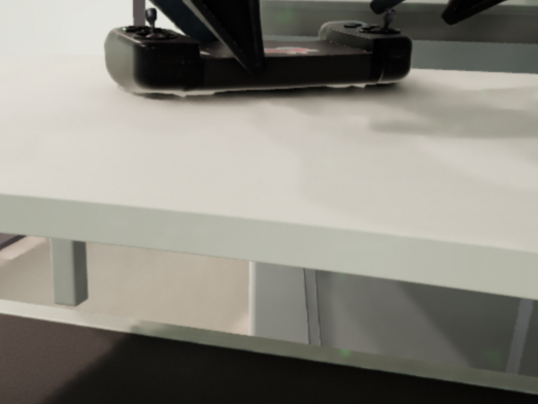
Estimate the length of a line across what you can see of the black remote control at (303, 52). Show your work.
Real size ~ 22.2 cm
Opposite edges: (104, 51), (412, 53)
Apparent size = sqrt((412 - 104)**2 + (53 - 51)**2) = 308 px
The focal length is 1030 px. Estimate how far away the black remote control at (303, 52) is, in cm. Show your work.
Distance from the camera = focal length * real size / apparent size = 1030 * 22.2 / 308 = 74.2 cm
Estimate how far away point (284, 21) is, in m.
1.144
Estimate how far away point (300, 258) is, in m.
0.396
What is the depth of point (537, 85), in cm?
78.6
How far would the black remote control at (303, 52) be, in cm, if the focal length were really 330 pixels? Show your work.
Distance from the camera = focal length * real size / apparent size = 330 * 22.2 / 308 = 23.8 cm
